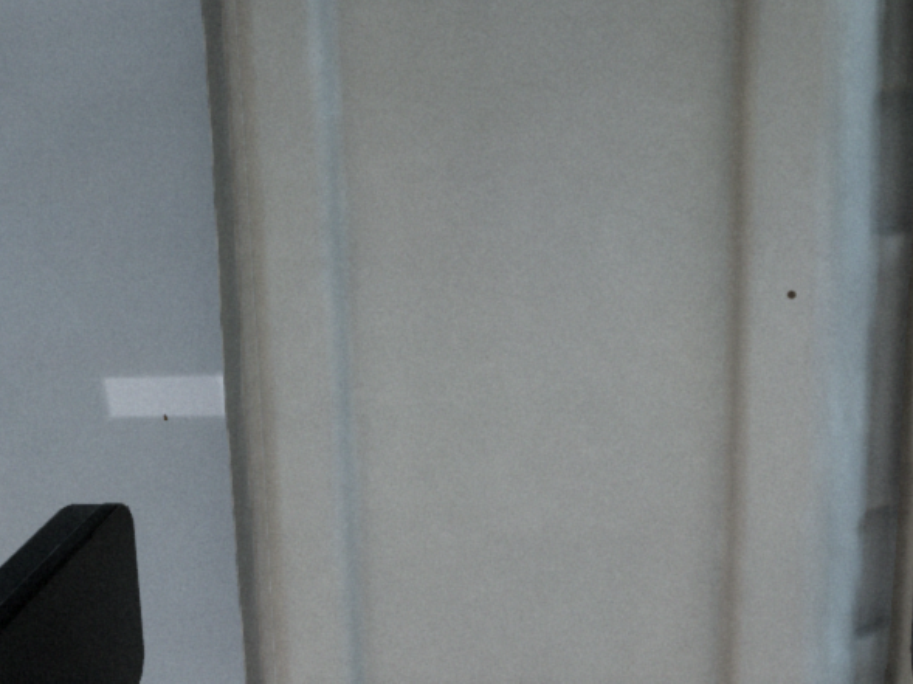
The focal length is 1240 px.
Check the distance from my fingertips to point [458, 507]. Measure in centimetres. Point [458, 507] is 9.1 centimeters away.
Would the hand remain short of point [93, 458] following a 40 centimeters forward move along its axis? no
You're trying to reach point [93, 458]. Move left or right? Confirmed: left.
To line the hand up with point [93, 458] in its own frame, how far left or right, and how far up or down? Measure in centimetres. To line the gripper up with point [93, 458] in its own frame, it should move 13.6 centimeters left and 6.7 centimeters down.
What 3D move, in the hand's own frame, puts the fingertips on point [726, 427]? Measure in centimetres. It's 3.1 centimeters right, 1.3 centimeters down and 7.4 centimeters forward in the gripper's frame.
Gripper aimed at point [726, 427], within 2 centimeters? no
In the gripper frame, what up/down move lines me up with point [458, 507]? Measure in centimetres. The gripper's vertical error to point [458, 507], expressed in its own frame, is 3.3 centimeters down.
